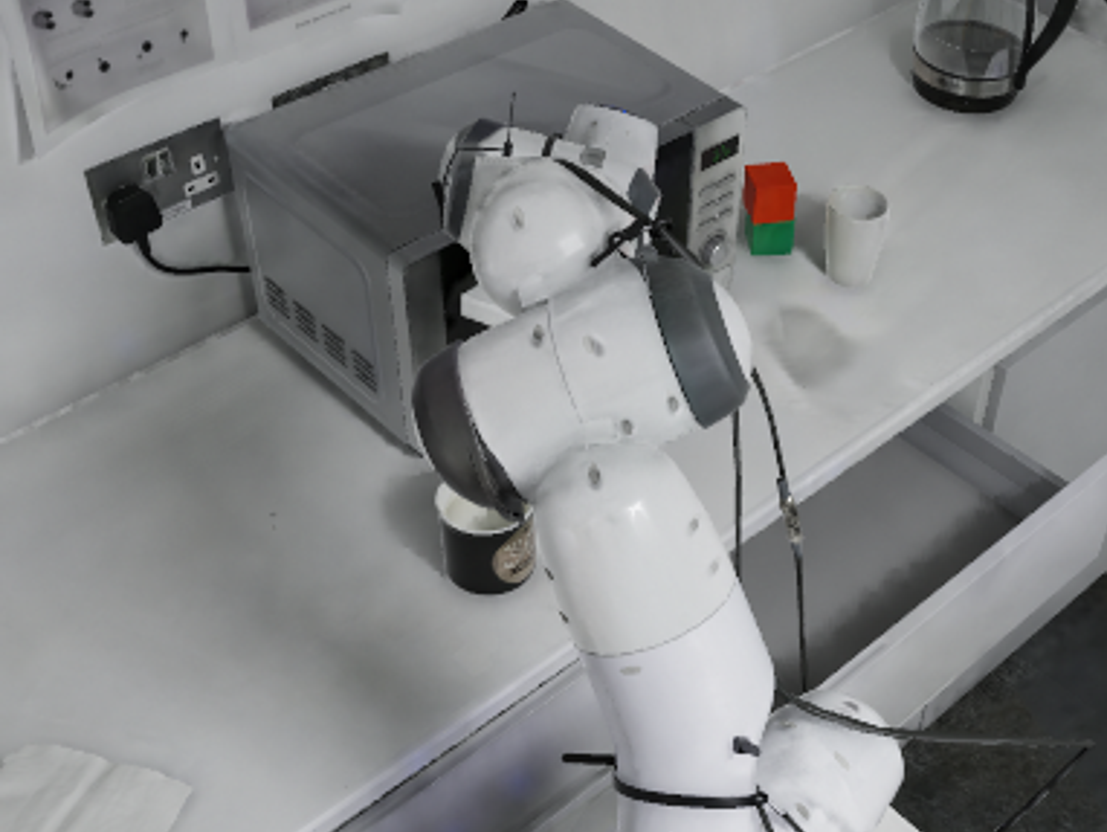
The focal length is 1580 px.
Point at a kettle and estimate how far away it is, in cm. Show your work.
Pixel: (995, 44)
Endpoints: (913, 39), (1057, 39)
Apparent size = 1057 - 913 = 144 px
Actual size ≈ 18.9 cm
Distance from the camera = focal length × actual size / apparent size = 1580 × 18.9 / 144 = 207.4 cm
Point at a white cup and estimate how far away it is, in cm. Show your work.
Pixel: (856, 233)
Endpoints: (857, 186), (857, 286)
Apparent size = 286 - 186 = 100 px
Actual size ≈ 11.3 cm
Distance from the camera = focal length × actual size / apparent size = 1580 × 11.3 / 100 = 178.5 cm
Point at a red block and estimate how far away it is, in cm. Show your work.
Pixel: (769, 204)
Endpoints: (769, 163), (769, 222)
Apparent size = 222 - 163 = 59 px
Actual size ≈ 6.8 cm
Distance from the camera = focal length × actual size / apparent size = 1580 × 6.8 / 59 = 182.1 cm
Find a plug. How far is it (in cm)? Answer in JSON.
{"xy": [131, 210], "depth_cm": 151.6}
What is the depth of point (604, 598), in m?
0.921
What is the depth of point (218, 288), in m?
1.674
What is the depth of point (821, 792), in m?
1.037
